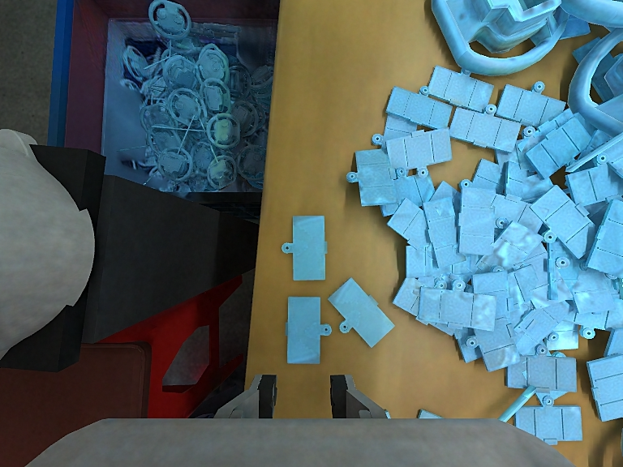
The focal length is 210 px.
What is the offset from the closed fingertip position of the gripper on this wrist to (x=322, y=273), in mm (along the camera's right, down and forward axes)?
(14, -72, 23)

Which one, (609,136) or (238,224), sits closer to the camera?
(609,136)

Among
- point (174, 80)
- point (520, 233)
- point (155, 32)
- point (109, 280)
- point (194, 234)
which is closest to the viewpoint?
point (520, 233)

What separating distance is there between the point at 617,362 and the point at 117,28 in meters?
1.25

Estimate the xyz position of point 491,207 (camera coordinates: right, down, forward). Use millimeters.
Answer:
(140, -20, 160)

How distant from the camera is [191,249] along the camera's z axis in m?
0.30

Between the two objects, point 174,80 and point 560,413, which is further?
point 174,80

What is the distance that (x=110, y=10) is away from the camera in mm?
623

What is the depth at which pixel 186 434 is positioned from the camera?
8.5 centimetres

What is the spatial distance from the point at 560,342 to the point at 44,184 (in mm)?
413

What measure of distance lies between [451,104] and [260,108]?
0.69 metres

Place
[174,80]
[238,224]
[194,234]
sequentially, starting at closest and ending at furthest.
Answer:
[194,234]
[238,224]
[174,80]

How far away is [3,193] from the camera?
12.7 centimetres

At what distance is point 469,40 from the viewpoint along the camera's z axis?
0.17 m

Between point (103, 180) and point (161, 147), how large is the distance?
0.61 metres

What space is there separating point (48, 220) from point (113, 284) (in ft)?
0.22

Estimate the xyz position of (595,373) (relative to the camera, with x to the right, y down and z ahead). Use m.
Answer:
(0.220, 0.108, 0.159)

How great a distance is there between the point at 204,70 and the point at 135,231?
2.252ft

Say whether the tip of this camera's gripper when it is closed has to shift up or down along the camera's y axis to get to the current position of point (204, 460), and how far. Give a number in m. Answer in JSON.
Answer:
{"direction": "up", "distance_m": 0.022}

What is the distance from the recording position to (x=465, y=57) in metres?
0.17

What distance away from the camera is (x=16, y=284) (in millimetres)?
127

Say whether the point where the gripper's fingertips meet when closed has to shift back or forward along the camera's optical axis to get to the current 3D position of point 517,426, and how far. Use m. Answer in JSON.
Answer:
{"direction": "forward", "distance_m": 0.019}

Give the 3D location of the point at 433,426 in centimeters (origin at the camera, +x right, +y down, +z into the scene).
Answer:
(5.3, 8.3, 8.9)

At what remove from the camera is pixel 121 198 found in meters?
0.18

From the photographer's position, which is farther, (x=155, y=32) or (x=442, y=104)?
(x=155, y=32)

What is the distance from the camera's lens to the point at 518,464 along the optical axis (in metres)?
0.07

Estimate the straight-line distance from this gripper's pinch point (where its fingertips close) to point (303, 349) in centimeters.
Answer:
2.4
